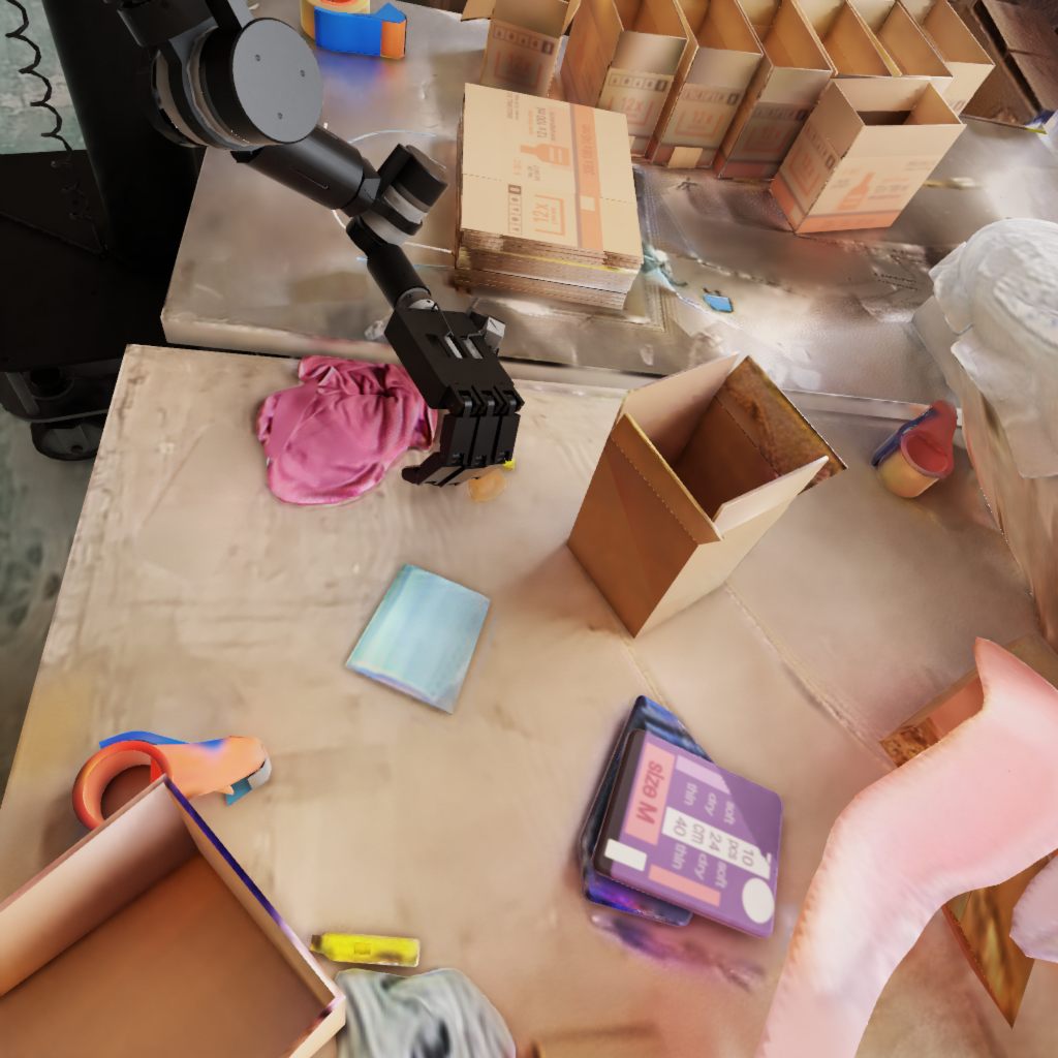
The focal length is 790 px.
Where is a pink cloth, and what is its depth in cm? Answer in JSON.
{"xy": [364, 419], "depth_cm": 100.3}
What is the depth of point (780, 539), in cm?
108.6
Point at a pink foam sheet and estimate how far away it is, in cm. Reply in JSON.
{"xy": [879, 874], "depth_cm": 65.2}
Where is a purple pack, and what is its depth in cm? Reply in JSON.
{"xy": [677, 815], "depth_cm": 84.7}
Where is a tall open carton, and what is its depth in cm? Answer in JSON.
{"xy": [677, 511], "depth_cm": 77.1}
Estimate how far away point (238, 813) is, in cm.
78.4
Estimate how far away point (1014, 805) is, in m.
0.734
